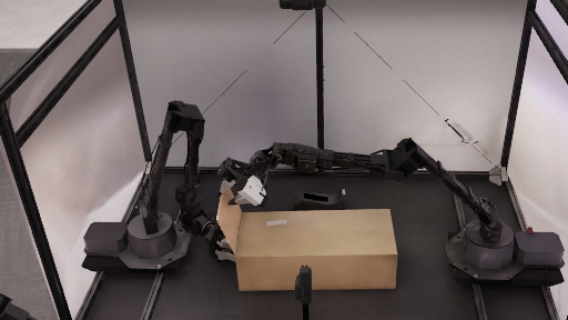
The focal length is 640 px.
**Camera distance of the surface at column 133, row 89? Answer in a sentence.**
It's about 6.7 feet away.

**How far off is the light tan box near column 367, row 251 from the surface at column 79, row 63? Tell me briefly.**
Straight line: 2.9 feet.

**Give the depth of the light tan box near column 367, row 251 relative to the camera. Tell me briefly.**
Close to 5.4 feet.

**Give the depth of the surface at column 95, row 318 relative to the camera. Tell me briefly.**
Around 5.4 feet.

